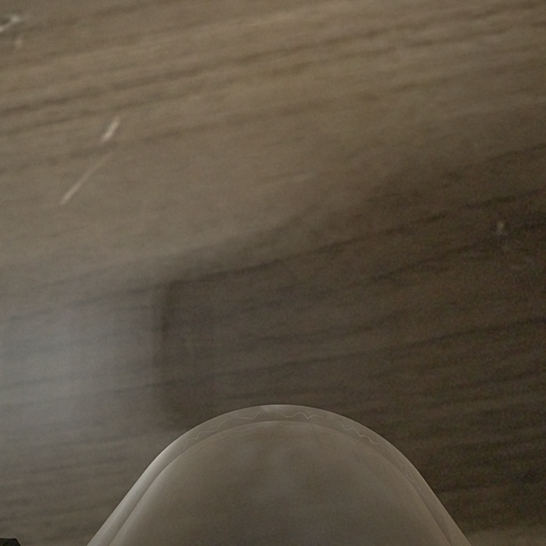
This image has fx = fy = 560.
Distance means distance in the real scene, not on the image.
- Let me check the distance from the point at 359,120 to the point at 96,119. Tell me briefly.
- Best guess: 6.2 cm.
- If I'm looking through this camera, how far away is the point at 359,120? Answer in a sentence.
- That's 13.0 cm.
- What's the z-distance of the point at 216,240 from the camera? Tell me briefly.
- Close to 13.2 cm.
